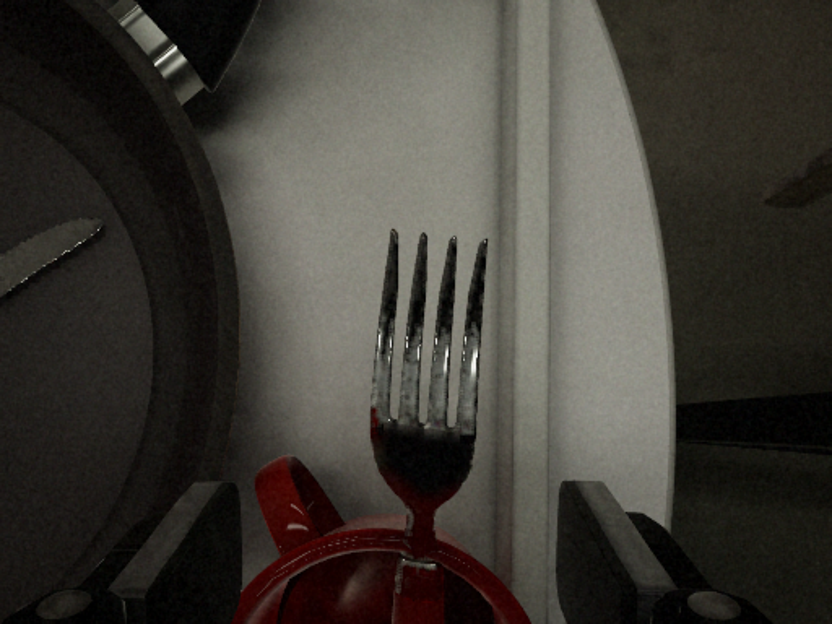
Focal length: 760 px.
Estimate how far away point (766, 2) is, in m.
1.097
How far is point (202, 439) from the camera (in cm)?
25.4
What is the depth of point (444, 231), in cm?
29.1
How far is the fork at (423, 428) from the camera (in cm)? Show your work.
Real size ≈ 2.4 cm
Endpoints: (370, 425), (475, 431)
Apparent size = √((475 − 370)² + (431 − 425)²) = 105 px
Distance from the camera = focal length × real size ÷ apparent size = 760 × 2.4 ÷ 105 = 17.4 cm
